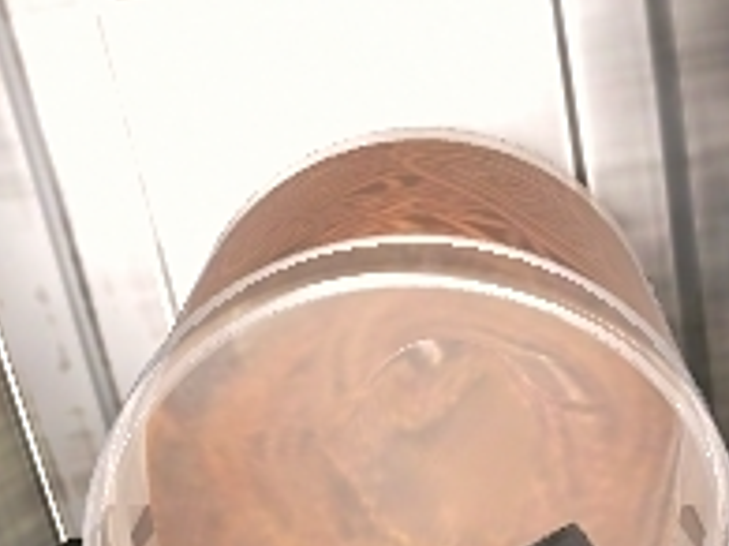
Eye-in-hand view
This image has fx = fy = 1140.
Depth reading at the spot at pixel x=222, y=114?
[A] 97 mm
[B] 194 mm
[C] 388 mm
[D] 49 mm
B
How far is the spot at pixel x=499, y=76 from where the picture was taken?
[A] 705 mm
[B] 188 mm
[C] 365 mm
B
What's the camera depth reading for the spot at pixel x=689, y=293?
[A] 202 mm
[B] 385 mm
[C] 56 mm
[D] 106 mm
A
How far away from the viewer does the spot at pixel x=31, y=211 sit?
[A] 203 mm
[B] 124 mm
A
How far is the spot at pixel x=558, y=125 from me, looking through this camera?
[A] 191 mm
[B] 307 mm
A
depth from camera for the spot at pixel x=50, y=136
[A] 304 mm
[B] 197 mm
B
